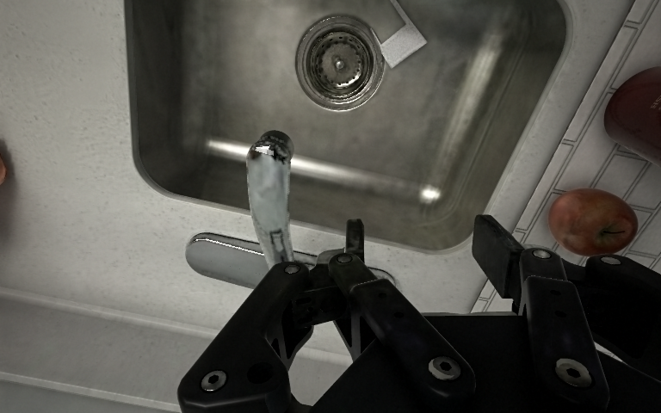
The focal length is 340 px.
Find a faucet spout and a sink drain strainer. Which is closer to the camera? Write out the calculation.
Faucet spout: pixel (269, 217), depth: about 21.7 cm
Sink drain strainer: pixel (338, 70), depth: about 47.9 cm
Depths: 21.7 < 47.9
Closer: faucet spout
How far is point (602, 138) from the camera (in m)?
0.317
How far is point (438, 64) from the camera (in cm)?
43.8
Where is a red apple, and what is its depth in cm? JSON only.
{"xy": [612, 219], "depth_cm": 29.5}
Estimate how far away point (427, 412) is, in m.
0.068
